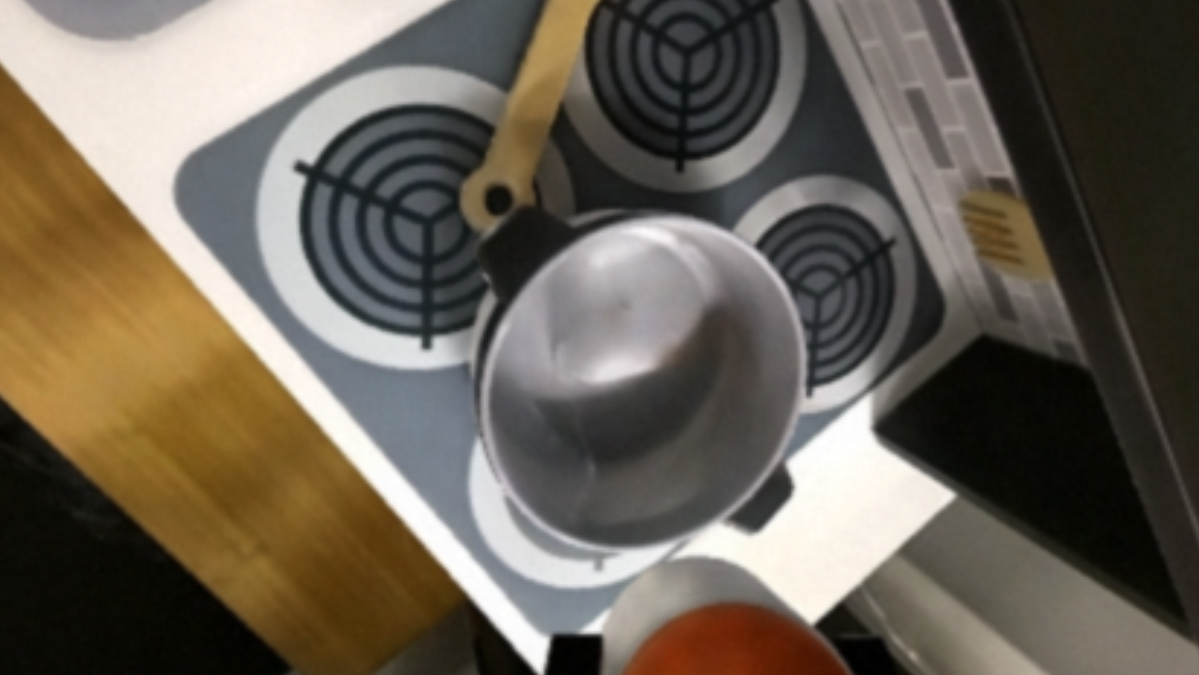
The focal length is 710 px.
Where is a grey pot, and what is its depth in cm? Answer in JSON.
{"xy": [664, 385], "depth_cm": 31.6}
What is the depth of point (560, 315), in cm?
29.4
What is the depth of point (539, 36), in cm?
26.8
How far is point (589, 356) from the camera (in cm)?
30.1
